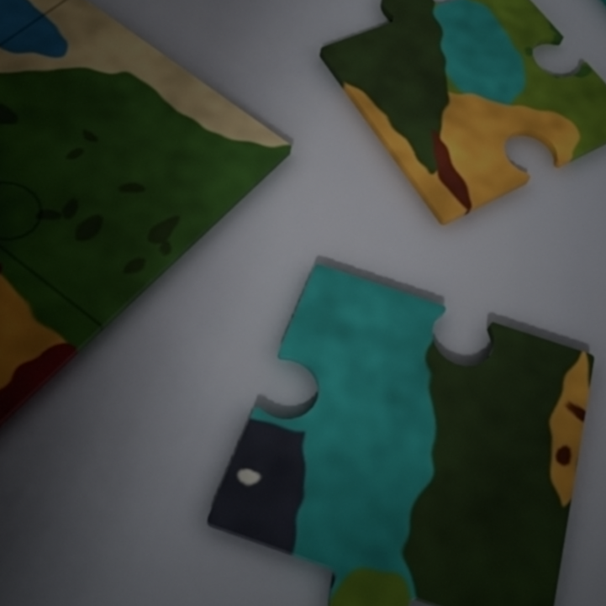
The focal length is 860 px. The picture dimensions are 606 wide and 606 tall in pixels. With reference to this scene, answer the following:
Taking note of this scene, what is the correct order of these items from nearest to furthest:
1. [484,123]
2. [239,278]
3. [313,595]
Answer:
[313,595] → [239,278] → [484,123]

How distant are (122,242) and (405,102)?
0.071 metres

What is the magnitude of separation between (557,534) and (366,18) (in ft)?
0.413

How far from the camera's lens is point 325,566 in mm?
144

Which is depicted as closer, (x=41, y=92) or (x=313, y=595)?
(x=313, y=595)

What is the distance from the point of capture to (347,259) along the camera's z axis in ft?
0.571

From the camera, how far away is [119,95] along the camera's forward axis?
0.598 feet

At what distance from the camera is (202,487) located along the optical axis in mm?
149

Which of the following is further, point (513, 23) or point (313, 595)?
point (513, 23)

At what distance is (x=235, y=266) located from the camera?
0.558 feet

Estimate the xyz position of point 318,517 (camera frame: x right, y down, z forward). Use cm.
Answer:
(0.3, 3.6, 14.7)

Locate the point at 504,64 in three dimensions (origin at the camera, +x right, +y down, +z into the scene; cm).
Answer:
(4.8, -5.6, 20.1)

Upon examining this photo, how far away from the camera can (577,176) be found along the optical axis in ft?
0.629

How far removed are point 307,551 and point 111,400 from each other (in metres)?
0.044

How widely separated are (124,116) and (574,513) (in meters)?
0.118

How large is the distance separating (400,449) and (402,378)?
1.4 cm

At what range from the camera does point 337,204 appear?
18.0cm

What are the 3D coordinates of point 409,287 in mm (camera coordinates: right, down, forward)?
(22, -3, 173)

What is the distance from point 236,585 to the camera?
5.61 inches

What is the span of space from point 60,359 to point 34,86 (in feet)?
0.203

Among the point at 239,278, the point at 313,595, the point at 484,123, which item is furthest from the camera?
the point at 484,123

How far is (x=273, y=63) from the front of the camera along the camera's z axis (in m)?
0.195
